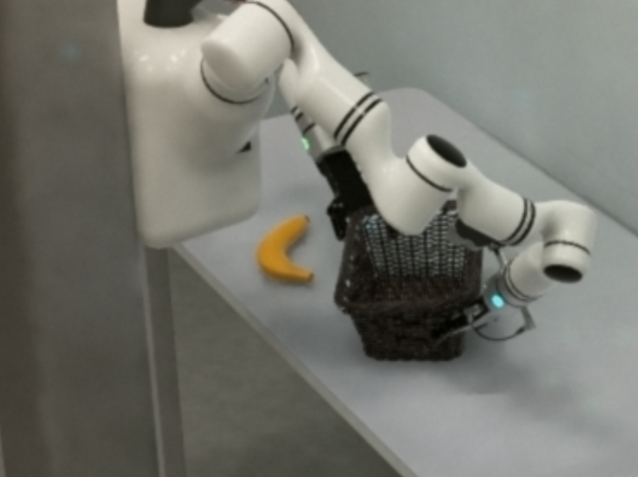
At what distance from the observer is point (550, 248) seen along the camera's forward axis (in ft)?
8.43

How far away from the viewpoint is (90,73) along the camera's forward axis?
8.564 ft

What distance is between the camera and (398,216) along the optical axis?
2.49m

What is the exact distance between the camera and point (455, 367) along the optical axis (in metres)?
2.91

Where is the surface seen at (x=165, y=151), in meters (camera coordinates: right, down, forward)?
(-0.188, -0.107, 2.685)

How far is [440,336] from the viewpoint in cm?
283.2

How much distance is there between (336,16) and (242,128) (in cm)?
140.8

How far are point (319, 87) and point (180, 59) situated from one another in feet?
0.77

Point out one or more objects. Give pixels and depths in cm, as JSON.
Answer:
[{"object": "yellow banana", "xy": [270, 254], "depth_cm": 315.1}]

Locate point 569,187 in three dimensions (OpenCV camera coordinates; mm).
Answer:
(390, -79, 3392)

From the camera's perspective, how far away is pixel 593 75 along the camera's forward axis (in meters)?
3.25

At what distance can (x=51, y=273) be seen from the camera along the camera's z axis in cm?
268.3

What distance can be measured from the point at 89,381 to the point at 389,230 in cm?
55.2

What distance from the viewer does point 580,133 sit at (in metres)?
3.32
